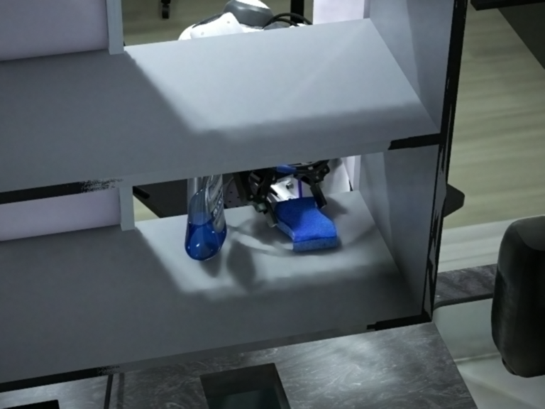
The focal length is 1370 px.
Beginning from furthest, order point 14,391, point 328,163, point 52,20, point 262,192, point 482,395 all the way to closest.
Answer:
point 328,163
point 482,395
point 14,391
point 262,192
point 52,20

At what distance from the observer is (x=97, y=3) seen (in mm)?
1908

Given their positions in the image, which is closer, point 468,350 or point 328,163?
point 468,350

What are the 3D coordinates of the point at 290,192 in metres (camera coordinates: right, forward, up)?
(0.041, 3.092, 0.028)

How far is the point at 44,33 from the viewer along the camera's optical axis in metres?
1.916

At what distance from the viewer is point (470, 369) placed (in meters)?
2.789

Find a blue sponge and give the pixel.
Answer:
[316, 232]

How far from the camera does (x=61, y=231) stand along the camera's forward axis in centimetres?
212.8

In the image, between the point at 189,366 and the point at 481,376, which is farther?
the point at 481,376

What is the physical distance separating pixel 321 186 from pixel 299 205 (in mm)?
47

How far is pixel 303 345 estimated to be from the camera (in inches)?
103.57

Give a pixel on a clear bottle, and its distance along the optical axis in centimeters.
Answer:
(206, 245), 205.6 centimeters

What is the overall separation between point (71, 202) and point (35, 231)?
2.96 inches

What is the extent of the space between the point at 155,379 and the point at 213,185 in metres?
0.654

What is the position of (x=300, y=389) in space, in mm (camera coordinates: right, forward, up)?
(52, 2537, -342)

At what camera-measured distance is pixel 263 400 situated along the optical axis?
2.783 m

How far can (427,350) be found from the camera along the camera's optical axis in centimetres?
262.4

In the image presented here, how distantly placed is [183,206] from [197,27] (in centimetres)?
106.1

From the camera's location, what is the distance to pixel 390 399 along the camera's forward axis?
2519 mm
